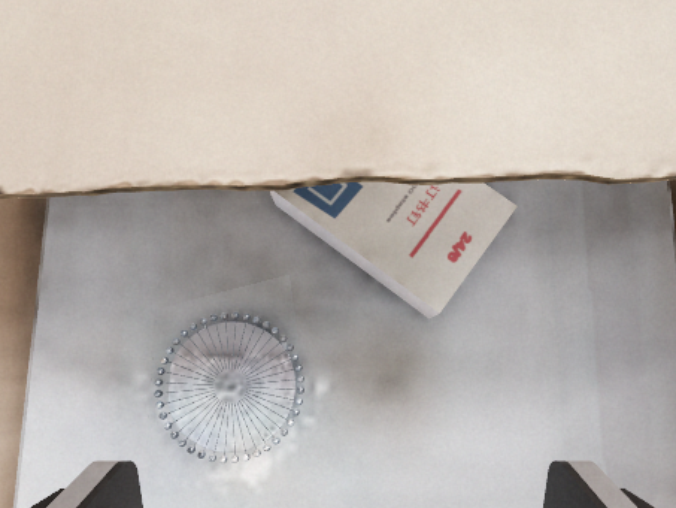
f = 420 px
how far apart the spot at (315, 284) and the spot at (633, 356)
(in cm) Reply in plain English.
Around 16.6 centimeters.

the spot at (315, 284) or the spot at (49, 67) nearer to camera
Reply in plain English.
The spot at (49, 67) is closest.

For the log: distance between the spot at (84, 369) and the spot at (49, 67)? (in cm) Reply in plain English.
~14.6 centimeters

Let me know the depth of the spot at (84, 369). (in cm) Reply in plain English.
Roughly 20.2 centimeters from the viewpoint.

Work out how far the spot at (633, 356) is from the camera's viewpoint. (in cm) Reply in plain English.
The camera is 19.8 centimeters from the spot at (633, 356).

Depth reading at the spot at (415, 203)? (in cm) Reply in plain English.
The camera is 21.8 centimeters from the spot at (415, 203).

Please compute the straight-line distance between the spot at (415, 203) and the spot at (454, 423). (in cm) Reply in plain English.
Somewhere around 11.8 centimeters.

